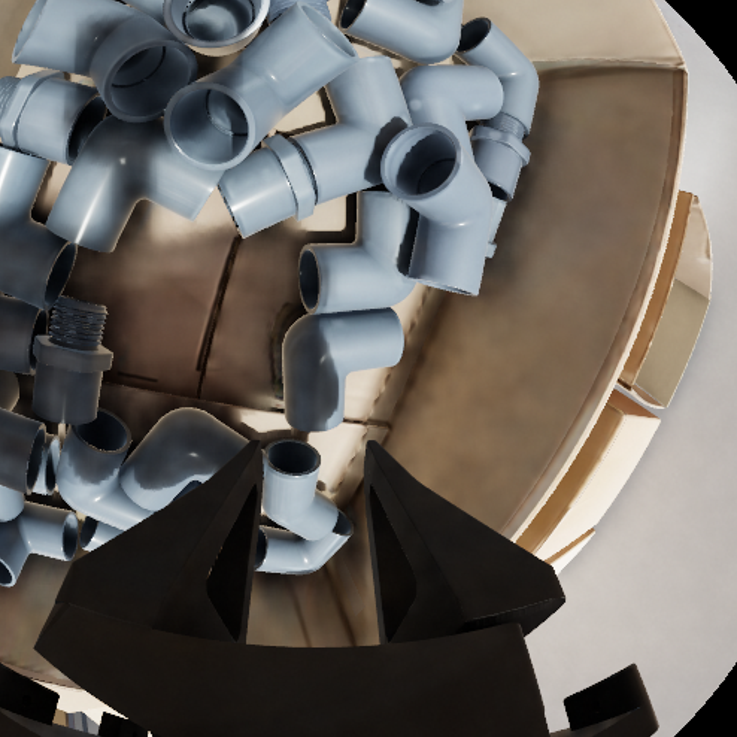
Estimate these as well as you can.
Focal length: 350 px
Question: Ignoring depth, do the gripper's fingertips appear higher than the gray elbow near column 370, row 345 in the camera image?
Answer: No.

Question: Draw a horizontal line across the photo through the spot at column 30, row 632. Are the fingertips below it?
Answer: No.

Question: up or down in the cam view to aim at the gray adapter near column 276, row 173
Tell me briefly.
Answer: Should be up.

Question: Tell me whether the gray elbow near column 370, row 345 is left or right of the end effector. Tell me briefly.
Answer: From what I can see, right.

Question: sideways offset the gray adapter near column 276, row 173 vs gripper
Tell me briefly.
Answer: Should be 1 cm left.

